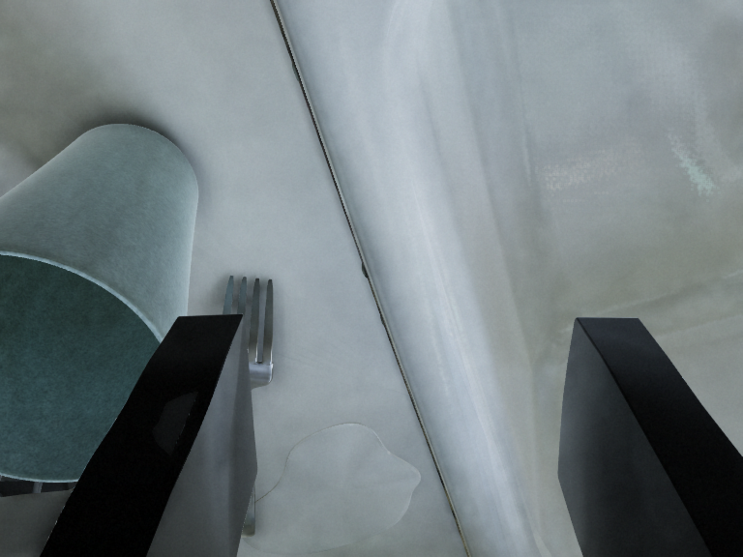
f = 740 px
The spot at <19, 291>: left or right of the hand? left
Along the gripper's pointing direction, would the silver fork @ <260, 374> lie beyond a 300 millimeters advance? nope
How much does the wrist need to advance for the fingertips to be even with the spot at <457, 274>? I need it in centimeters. about 24.0 centimeters
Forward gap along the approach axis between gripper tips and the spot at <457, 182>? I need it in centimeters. about 26.7 centimeters
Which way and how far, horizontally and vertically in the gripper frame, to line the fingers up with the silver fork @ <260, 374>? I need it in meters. 0.058 meters left, 0.145 meters down
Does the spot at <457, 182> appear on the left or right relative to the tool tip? right
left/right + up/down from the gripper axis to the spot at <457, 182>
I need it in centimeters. 3.7 centimeters right, 5.3 centimeters down
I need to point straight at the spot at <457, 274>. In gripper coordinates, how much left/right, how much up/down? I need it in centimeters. 3.6 centimeters right, 8.9 centimeters down
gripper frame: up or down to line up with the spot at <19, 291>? down
